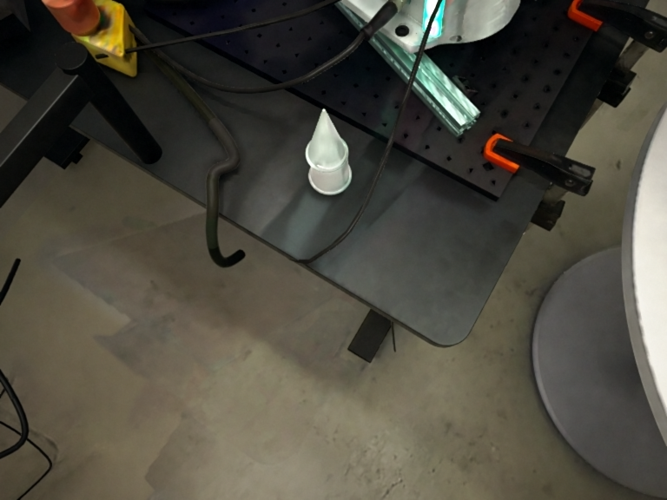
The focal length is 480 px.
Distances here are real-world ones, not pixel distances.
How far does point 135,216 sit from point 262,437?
27.10 inches

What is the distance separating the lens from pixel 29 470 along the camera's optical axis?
115.8 centimetres

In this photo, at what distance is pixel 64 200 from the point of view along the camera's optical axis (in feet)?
4.466

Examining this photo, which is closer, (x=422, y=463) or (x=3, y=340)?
(x=422, y=463)

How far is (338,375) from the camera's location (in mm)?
1207

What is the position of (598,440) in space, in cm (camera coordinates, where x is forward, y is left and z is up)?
(113.2, -62.2, -44.7)

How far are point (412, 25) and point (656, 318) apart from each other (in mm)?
395

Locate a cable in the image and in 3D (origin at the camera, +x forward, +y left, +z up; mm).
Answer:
[212,194], at (480, 120, 55)

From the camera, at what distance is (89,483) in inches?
45.17

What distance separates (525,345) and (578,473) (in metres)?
0.308

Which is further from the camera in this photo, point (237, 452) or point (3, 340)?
point (3, 340)

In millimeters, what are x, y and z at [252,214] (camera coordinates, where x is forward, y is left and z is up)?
(496, 83, 36)

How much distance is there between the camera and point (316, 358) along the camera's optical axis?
48.02 inches

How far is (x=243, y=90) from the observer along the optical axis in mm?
493

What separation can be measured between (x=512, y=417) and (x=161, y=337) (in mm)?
900

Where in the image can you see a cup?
[320,182]

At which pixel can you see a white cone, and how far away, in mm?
(325, 149), 431 mm

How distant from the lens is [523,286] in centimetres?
126.2

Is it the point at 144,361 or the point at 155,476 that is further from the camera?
the point at 144,361

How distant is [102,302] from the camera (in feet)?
4.180
